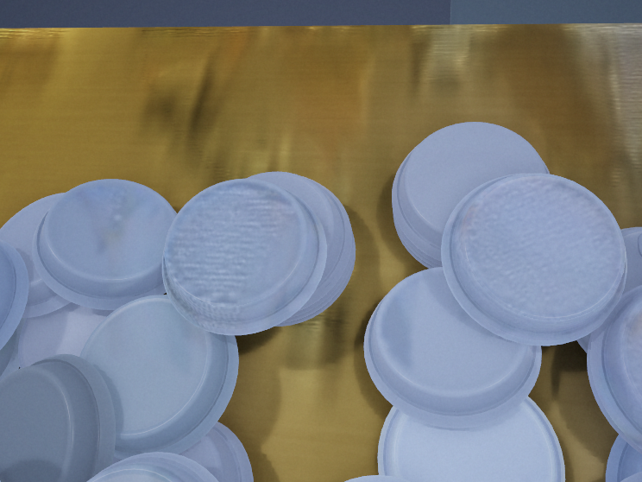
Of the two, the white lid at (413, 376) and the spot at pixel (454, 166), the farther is the spot at pixel (454, 166).
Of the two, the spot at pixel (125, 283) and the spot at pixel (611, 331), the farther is the spot at pixel (125, 283).
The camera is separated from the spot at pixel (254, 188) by 28.3 centimeters.
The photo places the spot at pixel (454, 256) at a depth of 26.2 centimeters.
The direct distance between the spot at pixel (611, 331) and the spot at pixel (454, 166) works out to 10.7 centimeters.
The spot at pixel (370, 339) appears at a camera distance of 28.0 centimeters.
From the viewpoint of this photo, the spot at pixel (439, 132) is 30.1 centimeters away.
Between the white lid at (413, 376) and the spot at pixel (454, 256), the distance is 5.7 centimeters.
